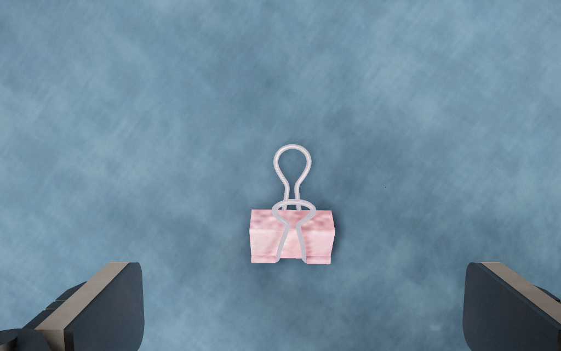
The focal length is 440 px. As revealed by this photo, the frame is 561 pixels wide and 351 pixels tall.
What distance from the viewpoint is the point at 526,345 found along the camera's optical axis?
0.279 feet

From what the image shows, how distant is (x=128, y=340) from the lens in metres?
0.103

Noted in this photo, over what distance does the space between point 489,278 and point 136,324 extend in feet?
0.275

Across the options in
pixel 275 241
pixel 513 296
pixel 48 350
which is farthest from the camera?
pixel 275 241

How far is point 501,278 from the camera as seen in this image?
98 millimetres

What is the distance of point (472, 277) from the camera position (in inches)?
4.30

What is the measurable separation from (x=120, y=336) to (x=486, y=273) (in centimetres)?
8.3

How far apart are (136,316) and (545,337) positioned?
0.088m

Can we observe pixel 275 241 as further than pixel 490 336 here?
Yes

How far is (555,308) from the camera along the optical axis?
8.3 centimetres

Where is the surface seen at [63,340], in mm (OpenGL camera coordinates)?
(-37, -28, -76)

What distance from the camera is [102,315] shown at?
88 millimetres

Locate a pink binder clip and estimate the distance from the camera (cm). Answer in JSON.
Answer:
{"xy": [295, 237], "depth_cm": 16.5}

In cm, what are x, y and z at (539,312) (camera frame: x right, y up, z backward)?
(4.8, -2.5, -8.2)

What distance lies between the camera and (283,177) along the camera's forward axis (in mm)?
171

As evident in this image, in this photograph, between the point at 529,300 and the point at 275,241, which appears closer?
the point at 529,300

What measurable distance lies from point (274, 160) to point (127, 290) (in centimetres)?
8.2

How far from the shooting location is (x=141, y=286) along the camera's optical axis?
112mm
